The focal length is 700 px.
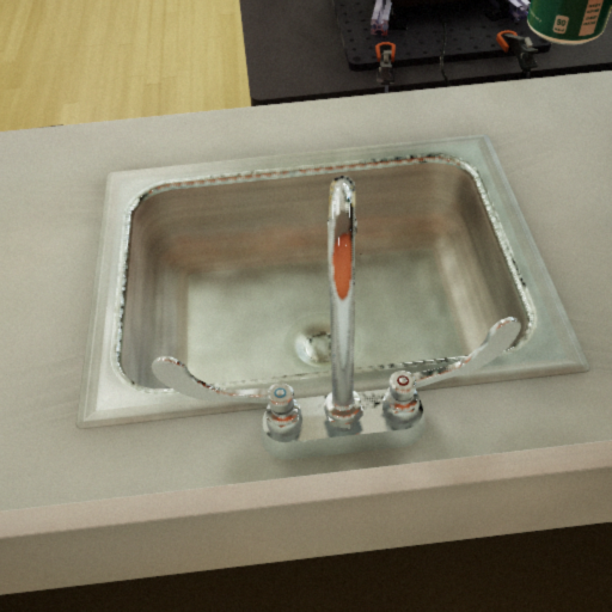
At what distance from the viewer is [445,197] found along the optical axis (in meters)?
0.907

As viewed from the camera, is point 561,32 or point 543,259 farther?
point 543,259

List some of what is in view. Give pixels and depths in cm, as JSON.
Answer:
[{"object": "faucet handle", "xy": [408, 385], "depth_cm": 57.9}, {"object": "faucet spout", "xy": [341, 187], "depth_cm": 47.1}]

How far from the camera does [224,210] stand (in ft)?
2.941

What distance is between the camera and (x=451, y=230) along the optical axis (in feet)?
3.015

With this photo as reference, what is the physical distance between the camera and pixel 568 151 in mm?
862

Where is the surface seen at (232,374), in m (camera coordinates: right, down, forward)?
(-0.085, 0.080, 0.809)

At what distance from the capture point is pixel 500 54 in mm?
1027

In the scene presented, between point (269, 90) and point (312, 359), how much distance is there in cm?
42.0

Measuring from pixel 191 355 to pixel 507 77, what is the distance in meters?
0.608

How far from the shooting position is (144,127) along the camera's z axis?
0.936 metres

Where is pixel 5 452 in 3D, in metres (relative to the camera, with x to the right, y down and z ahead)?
(-0.273, 0.133, 0.632)

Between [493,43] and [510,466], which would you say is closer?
[510,466]

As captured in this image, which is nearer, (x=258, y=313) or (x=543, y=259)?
(x=543, y=259)

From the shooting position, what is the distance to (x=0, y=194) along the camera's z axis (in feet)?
2.828

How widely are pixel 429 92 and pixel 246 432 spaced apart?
56.5 centimetres

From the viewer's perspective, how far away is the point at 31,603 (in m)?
0.575

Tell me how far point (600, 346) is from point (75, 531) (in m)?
0.499
